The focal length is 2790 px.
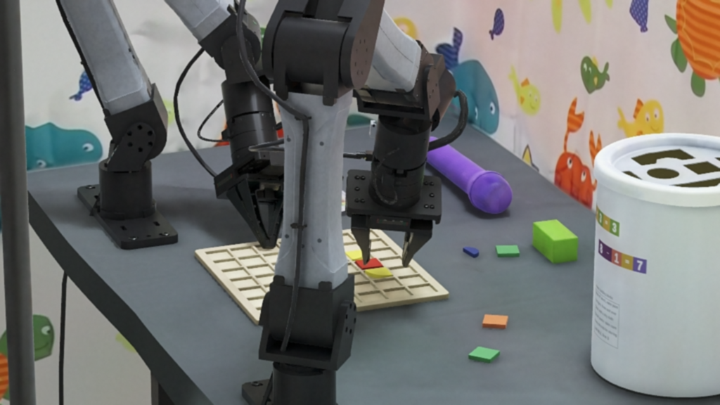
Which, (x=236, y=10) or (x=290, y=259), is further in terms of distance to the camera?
(x=236, y=10)

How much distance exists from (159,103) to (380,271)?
0.35 metres

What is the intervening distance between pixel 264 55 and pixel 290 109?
58 mm

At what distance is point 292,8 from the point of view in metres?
2.66

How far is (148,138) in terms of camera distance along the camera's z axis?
10.578 feet

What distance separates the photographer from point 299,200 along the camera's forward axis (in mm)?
2673

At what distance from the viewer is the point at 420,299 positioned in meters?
3.06

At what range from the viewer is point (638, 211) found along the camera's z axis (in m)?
2.77

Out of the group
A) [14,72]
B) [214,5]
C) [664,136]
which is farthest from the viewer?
[214,5]

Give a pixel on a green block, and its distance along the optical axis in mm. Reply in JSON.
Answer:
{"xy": [564, 250], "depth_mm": 3166}

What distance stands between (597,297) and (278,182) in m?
0.50

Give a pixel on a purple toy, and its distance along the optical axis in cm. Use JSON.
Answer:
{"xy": [478, 183], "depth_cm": 330.5}

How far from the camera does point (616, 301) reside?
2.82 metres

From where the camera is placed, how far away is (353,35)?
2623 mm

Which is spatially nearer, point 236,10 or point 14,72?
point 14,72

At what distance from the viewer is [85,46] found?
3.20 meters

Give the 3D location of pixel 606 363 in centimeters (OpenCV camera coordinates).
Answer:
(25.3, 16.5, 285.4)

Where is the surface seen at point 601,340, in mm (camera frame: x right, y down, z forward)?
(248, 142, 2856)

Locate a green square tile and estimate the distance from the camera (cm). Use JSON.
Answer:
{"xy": [477, 354], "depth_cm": 291.5}

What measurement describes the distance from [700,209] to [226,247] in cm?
66.5
